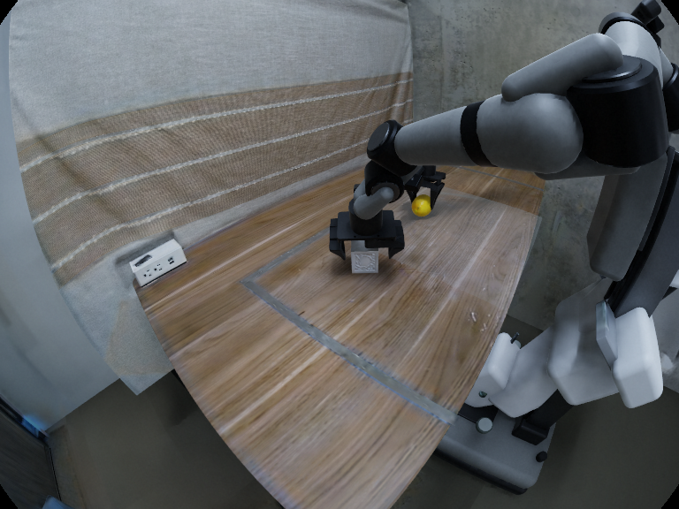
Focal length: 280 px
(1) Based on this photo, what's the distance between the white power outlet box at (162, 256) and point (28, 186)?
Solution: 38.0 cm
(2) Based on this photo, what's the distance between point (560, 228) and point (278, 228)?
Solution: 130.2 cm
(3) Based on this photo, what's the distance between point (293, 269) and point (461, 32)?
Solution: 135.3 cm
